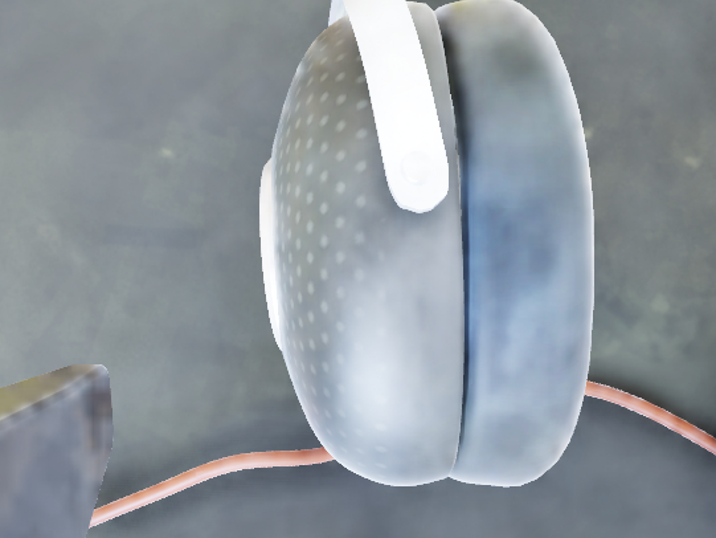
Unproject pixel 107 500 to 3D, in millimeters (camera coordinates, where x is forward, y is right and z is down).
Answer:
(244, -67, 62)

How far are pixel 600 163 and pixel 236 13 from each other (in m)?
0.115

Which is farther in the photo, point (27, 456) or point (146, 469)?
point (146, 469)

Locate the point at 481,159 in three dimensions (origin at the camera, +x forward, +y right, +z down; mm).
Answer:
(157, 21, -19)

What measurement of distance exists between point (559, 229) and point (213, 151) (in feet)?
0.441

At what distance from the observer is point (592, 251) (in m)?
0.159

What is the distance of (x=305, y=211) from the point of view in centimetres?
16.6

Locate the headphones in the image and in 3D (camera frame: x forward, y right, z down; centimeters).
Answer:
[395, 341], at (15.8, 0.6, 1.2)

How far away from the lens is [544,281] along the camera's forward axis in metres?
0.154

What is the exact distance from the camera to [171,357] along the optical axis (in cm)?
25.1

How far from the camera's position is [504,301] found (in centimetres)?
15.5

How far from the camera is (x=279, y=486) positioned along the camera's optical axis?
245 millimetres

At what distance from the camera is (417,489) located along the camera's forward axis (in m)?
0.245

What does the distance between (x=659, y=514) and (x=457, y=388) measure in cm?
11.2

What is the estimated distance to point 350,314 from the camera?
160 millimetres

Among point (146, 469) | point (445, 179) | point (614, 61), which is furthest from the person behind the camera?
point (614, 61)

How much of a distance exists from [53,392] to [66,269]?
17.1 centimetres
